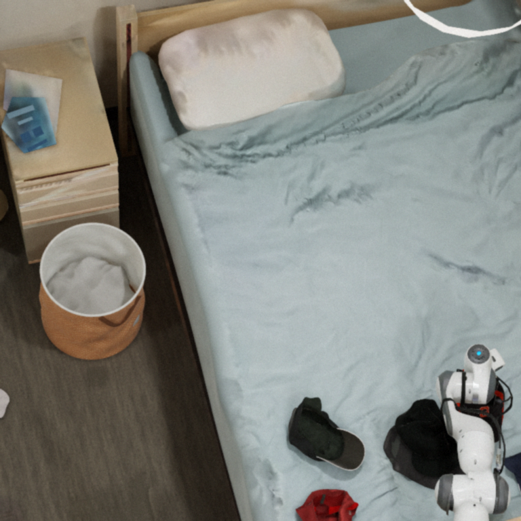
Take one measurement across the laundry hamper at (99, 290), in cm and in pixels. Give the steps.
Actual span ≈ 38.2 cm
Opposite edges: (40, 289), (144, 292)
Span in pixels = √((144 − 40)² + (292 − 289)²) = 104 px
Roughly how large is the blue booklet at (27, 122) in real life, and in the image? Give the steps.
Actual span ≈ 17.6 cm
Opposite edges: (2, 129), (50, 117)
Span in pixels = √((50 − 2)² + (129 − 117)²) = 49 px
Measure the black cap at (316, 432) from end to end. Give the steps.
Actual span ≈ 27.6 cm
Opposite edges: (293, 409), (354, 470)
Span in pixels = √((354 − 293)² + (470 − 409)²) = 86 px
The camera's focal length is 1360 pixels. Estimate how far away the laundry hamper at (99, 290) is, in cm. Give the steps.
Distance = focal length × actual span / span in pixels = 1360 × 38.2 / 104 = 499.5 cm
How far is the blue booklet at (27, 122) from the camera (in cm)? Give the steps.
Distance = focal length × actual span / span in pixels = 1360 × 17.6 / 49 = 488.5 cm
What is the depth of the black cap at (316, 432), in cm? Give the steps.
Distance = focal length × actual span / span in pixels = 1360 × 27.6 / 86 = 436.5 cm
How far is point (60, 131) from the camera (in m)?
4.937
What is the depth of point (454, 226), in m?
4.892
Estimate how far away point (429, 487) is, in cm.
445.9
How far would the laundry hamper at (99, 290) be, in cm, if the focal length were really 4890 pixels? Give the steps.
Distance = focal length × actual span / span in pixels = 4890 × 38.2 / 104 = 1796.1 cm
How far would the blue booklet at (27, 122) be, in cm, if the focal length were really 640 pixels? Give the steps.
Distance = focal length × actual span / span in pixels = 640 × 17.6 / 49 = 229.9 cm
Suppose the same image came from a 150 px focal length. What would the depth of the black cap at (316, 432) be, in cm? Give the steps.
Distance = focal length × actual span / span in pixels = 150 × 27.6 / 86 = 48.1 cm
